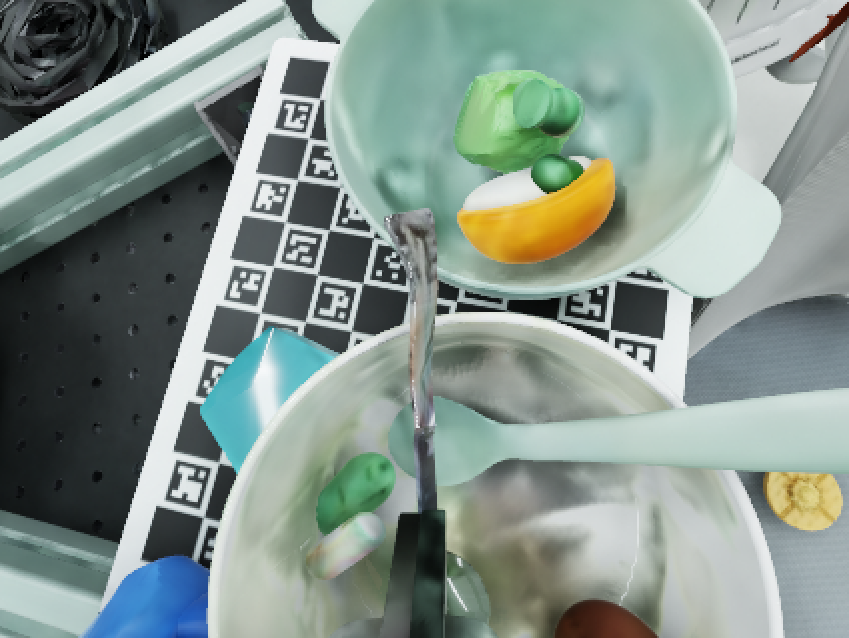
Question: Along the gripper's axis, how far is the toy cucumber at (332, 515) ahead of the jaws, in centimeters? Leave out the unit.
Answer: 1.9

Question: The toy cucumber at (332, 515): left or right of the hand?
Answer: left

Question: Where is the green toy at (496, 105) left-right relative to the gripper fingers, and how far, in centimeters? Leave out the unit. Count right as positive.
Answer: +2.2

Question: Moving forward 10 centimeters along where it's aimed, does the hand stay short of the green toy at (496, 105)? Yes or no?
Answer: No

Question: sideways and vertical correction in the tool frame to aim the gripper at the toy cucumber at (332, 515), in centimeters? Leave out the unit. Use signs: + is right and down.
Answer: [-3.2, +1.2]

